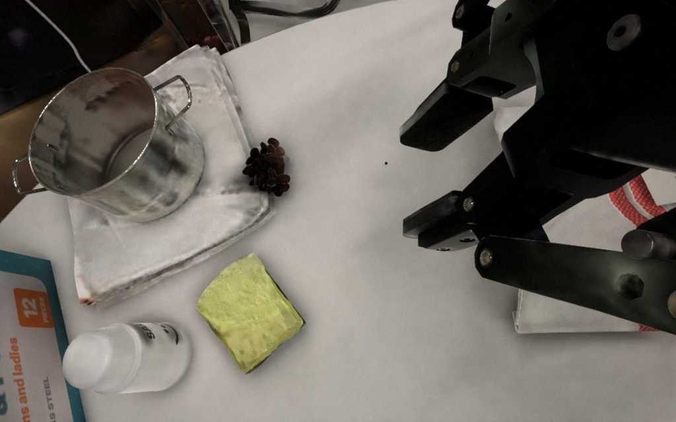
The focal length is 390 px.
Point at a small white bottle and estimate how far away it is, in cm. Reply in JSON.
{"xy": [94, 354], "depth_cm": 21.0}
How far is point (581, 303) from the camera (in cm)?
7.9
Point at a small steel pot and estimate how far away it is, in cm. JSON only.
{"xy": [96, 138], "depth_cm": 30.8}
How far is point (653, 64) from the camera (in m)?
0.072
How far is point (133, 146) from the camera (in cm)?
32.7
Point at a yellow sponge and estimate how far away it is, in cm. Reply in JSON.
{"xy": [260, 309], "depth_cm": 25.0}
